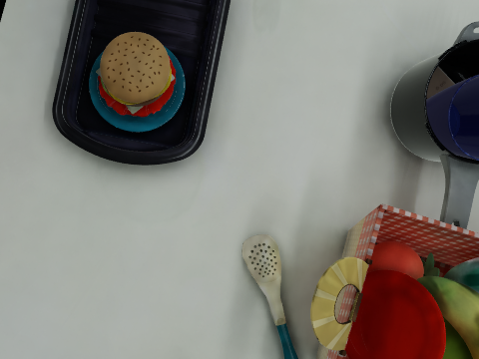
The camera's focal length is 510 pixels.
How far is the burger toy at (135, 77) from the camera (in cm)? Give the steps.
Actual size ~ 8.3 cm
Edges: (115, 37), (153, 113)
Size in pixels = sqrt((153 - 115)**2 + (113 - 37)**2) = 85 px
Depth = focal length * actual size / size in pixels = 510 * 8.3 / 85 = 49.8 cm
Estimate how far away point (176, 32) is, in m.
0.542
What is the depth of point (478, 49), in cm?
48.9
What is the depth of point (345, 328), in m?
0.429
